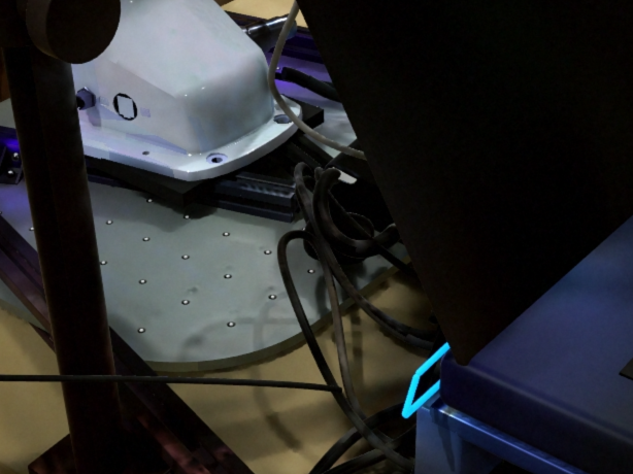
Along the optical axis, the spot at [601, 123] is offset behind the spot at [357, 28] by 12.9 cm.
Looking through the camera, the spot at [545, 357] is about 63.4 cm away.
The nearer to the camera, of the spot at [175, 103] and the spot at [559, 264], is the spot at [559, 264].
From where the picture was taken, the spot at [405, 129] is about 62.1 cm away.
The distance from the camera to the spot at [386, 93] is 61.5 cm.
